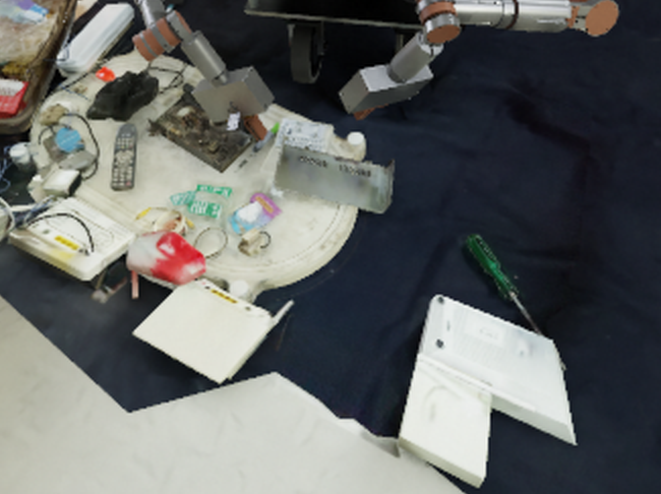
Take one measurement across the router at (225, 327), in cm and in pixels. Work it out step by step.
Physical span: about 19.7 cm
Opposite edges: (175, 288), (253, 350)
Apparent span = sqrt((253 - 175)^2 + (350 - 288)^2) = 100 px
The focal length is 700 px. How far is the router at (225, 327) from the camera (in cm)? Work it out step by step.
Depth = focal length * physical span / apparent span = 700 * 19.7 / 100 = 137.9 cm
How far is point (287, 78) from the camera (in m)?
1.805
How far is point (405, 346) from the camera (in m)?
1.330
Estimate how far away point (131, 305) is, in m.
1.446
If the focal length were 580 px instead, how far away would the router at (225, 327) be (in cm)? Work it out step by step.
Depth = focal length * physical span / apparent span = 580 * 19.7 / 100 = 114.3 cm
